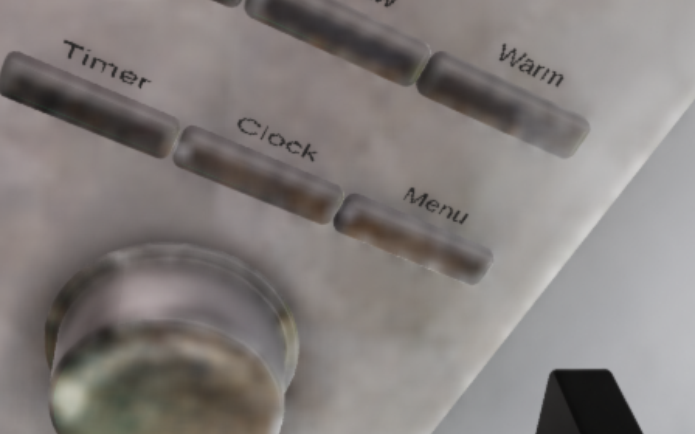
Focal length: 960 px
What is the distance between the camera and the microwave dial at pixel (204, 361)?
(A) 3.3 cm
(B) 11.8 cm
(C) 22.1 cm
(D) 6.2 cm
B
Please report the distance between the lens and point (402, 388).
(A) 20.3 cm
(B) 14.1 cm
B
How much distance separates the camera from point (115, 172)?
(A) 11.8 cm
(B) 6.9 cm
A
